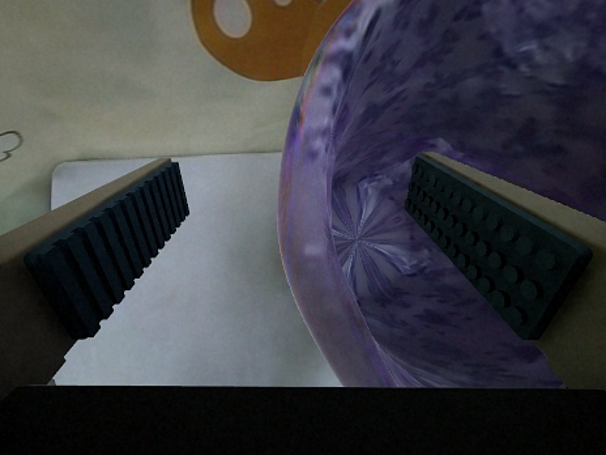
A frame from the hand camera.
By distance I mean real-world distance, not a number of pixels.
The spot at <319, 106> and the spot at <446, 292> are 30.0 cm apart.
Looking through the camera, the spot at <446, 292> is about 32.1 cm away.
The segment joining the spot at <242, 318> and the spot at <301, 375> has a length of 11.5 cm.
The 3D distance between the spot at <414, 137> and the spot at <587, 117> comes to 11.7 cm.
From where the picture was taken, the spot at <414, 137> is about 27.6 cm away.
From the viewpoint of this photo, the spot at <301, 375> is 36.9 cm away.
